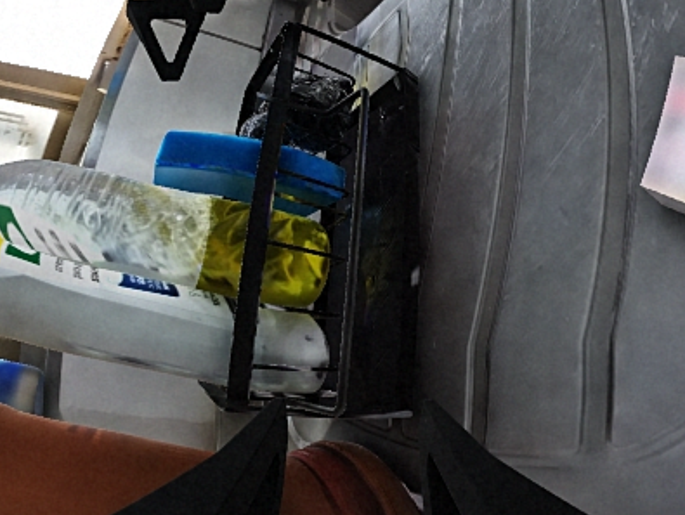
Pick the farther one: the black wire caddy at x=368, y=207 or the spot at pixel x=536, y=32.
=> The farther one is the black wire caddy at x=368, y=207.
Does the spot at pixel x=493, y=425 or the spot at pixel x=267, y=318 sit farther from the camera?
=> Probably the spot at pixel x=267, y=318.
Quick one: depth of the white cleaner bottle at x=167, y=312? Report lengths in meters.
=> I'd estimate 0.184 meters.
